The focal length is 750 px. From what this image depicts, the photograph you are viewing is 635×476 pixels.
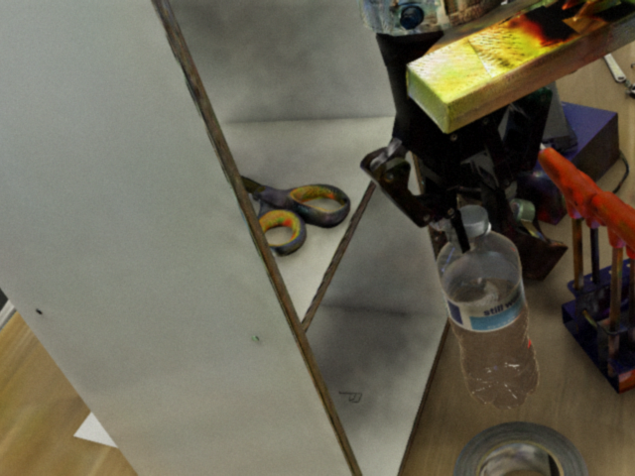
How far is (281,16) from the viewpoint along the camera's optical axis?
731mm

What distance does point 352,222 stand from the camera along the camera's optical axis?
653mm

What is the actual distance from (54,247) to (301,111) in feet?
1.034

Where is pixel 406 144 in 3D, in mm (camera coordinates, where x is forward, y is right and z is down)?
(470, 56, -59)

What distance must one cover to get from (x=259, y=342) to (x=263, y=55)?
1.076 feet

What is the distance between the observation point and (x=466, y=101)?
357 millimetres

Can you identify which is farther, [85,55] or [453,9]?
[85,55]

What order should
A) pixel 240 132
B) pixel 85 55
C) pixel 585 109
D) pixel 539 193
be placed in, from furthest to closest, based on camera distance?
1. pixel 585 109
2. pixel 539 193
3. pixel 240 132
4. pixel 85 55

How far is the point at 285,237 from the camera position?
2.159 ft

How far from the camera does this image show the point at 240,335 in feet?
1.932

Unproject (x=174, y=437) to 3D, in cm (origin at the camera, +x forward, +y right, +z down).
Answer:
(76.0, -14.6, 20.3)

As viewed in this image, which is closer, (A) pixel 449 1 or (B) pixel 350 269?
(A) pixel 449 1

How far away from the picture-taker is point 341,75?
753 millimetres

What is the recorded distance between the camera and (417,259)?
0.891 m

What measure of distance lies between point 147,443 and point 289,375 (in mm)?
269

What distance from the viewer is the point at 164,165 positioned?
1.591ft

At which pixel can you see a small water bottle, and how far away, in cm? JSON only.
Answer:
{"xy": [493, 360], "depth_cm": 60.2}

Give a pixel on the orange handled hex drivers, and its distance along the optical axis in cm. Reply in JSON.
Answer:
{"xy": [602, 203], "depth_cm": 68.6}

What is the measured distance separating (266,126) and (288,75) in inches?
2.74
